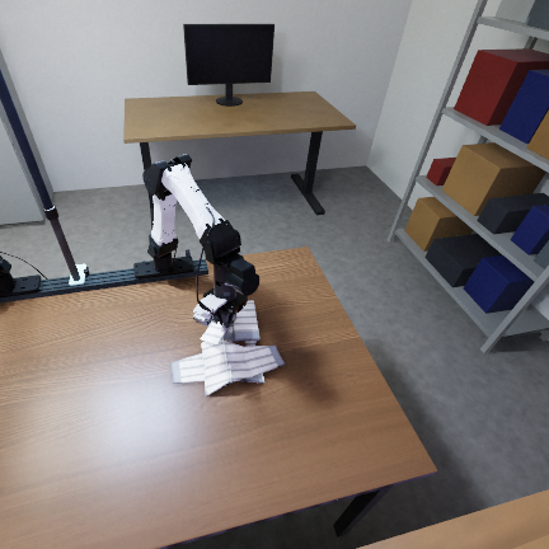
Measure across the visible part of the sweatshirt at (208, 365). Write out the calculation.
Actual size ≈ 25.7 cm
Edges: (174, 383), (256, 342)
Apparent size = √((256 - 174)² + (383 - 342)²) = 92 px
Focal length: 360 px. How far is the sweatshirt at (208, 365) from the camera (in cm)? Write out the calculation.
Depth = focal length × actual size / apparent size = 360 × 25.7 / 92 = 100.6 cm
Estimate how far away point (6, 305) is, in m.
1.12
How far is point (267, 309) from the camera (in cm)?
114.6
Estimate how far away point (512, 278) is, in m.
1.86
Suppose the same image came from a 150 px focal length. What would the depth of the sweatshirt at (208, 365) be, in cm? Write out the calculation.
Depth = focal length × actual size / apparent size = 150 × 25.7 / 92 = 41.9 cm
